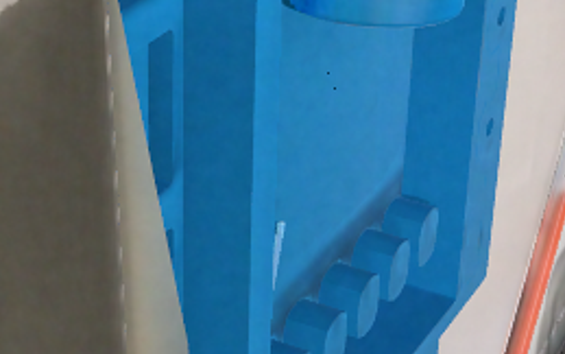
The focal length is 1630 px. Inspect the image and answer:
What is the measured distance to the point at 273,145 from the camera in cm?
14.4

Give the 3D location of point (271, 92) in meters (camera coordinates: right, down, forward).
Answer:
(-0.001, -0.007, 0.141)

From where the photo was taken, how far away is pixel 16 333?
0.400ft

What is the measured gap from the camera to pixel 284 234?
6.83 inches

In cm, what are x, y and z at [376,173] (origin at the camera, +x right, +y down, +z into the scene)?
(1.1, 0.0, 19.4)

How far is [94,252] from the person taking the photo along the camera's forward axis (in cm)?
13.0

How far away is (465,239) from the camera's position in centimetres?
20.4

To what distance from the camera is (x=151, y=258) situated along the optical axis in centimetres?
9.7

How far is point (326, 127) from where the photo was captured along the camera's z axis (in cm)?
17.6

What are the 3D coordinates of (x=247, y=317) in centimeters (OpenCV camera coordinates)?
(-0.3, 1.3, 14.9)

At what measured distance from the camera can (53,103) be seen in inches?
4.67

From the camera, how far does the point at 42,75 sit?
0.116 metres

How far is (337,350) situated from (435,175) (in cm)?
3.0
